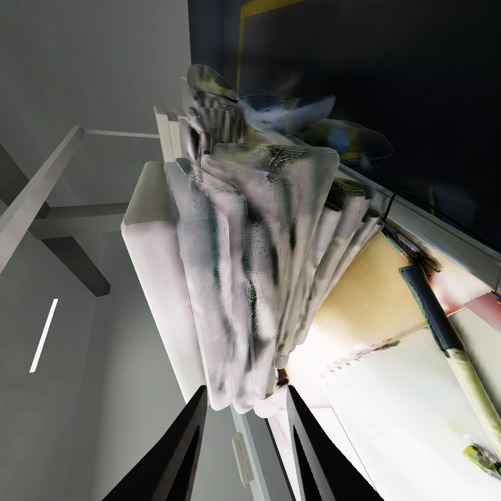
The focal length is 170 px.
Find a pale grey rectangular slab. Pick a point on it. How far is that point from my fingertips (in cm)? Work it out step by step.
Where the fingertips would meet: pixel (246, 393), depth ≈ 9.5 cm
Pale grey rectangular slab: pixel (162, 244), depth ≈ 12.9 cm
Forward = object depth - fingertip depth = 12.9 - 9.5 = 3.4 cm
Right of the fingertips ≈ -6.5 cm
Down from the fingertips ≈ -8.5 cm
Distance = sqrt(forward^2 + right^2 + down^2) = sqrt(3.4^2 + (-6.5)^2 + (-8.5)^2) = 11.2 cm
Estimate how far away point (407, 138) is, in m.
0.744
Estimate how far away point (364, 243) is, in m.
0.306
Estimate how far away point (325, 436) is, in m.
0.062
